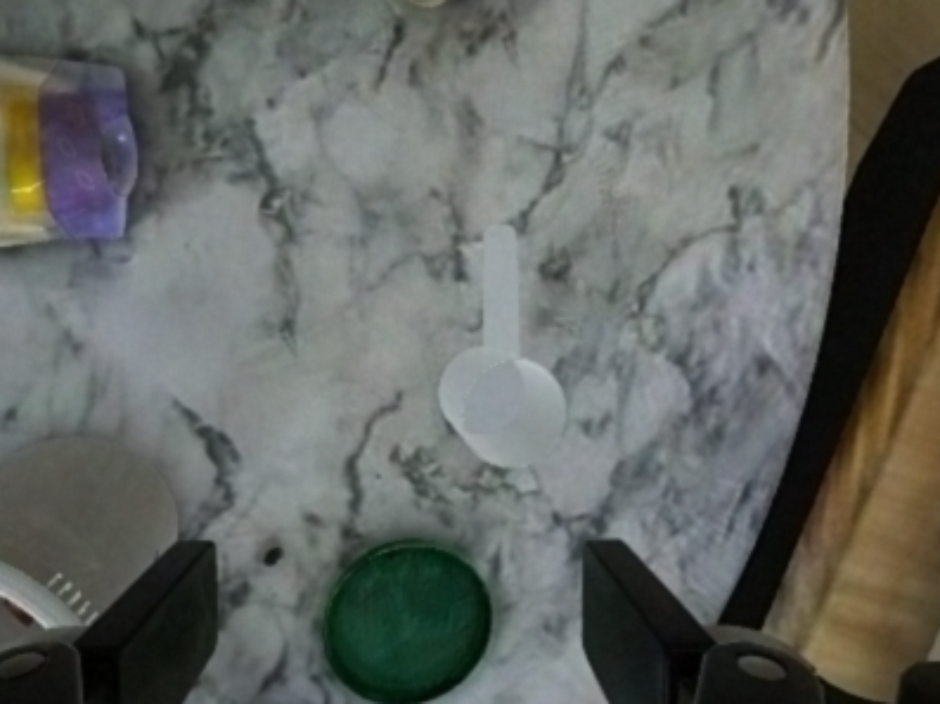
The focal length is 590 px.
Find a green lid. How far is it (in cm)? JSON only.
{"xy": [406, 622], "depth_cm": 30.1}
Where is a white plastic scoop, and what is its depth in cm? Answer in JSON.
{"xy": [510, 401], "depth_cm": 29.7}
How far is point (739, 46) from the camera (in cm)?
29.7
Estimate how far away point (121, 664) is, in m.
0.075
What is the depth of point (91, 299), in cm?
26.1
